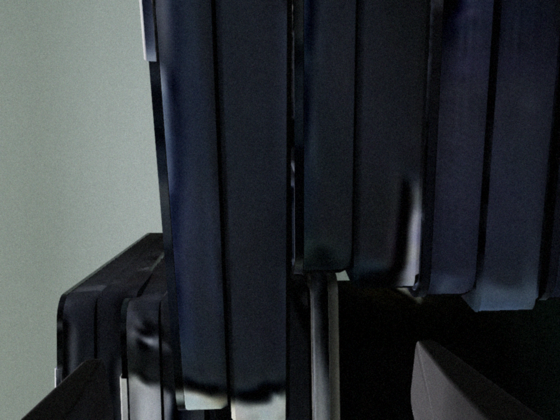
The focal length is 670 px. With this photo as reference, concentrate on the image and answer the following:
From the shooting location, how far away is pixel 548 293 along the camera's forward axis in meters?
0.146

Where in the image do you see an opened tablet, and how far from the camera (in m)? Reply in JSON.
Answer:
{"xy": [207, 168], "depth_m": 0.133}

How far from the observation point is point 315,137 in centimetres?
13.3

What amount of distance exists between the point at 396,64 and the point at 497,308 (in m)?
0.058

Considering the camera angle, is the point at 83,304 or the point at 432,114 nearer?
the point at 432,114

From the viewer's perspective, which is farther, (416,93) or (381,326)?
(381,326)

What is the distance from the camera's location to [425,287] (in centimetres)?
14.4

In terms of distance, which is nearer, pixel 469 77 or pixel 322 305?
pixel 469 77

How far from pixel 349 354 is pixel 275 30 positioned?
6.26 inches

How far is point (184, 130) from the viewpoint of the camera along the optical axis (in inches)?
5.10

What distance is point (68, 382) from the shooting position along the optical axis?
10.0cm

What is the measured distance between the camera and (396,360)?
25.4 centimetres

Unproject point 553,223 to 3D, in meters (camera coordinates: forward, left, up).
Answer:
(0.140, -0.057, -0.003)

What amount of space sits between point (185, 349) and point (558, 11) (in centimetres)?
10.5

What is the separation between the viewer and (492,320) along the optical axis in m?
0.266

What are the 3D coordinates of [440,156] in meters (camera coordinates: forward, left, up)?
(0.136, -0.033, 0.011)

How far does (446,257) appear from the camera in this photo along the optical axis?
0.142 meters
